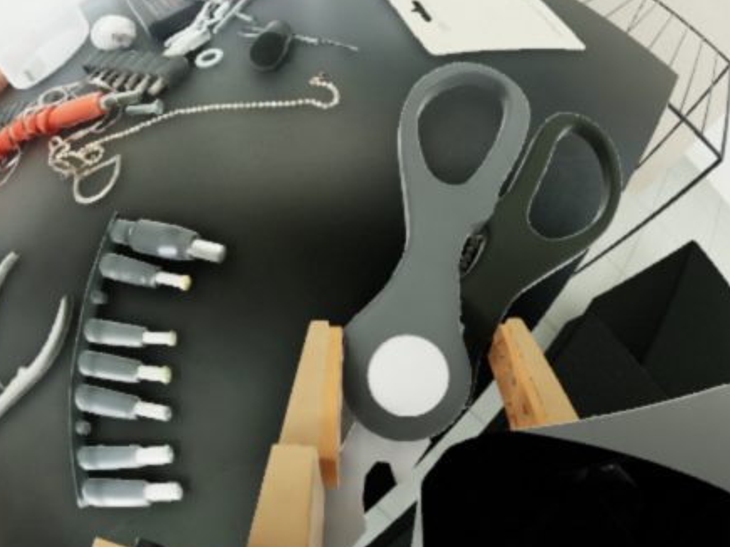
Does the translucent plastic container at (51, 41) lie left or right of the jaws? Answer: Looks like left.
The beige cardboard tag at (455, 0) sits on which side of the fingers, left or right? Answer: Right.
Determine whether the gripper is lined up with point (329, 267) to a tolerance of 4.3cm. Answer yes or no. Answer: Yes
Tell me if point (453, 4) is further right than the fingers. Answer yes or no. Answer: Yes
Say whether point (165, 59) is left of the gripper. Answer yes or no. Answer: Yes
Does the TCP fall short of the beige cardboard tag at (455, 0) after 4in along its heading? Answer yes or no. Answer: Yes
